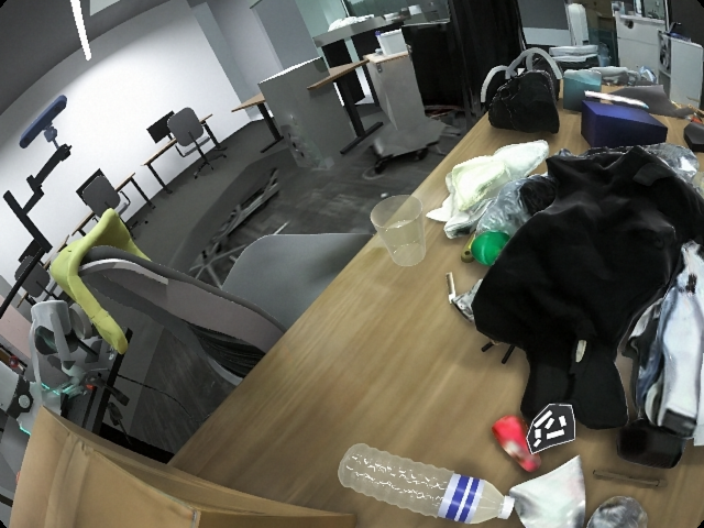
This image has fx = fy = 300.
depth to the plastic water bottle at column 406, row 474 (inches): 9.9
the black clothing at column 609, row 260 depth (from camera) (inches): 11.4
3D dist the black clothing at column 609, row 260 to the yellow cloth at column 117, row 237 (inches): 27.6
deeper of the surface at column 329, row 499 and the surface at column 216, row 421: surface at column 216, row 421
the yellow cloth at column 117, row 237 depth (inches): 14.2
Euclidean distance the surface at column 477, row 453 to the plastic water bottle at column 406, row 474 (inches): 3.9
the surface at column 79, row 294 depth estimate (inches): 9.5
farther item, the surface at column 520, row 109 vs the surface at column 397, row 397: surface at column 520, row 109
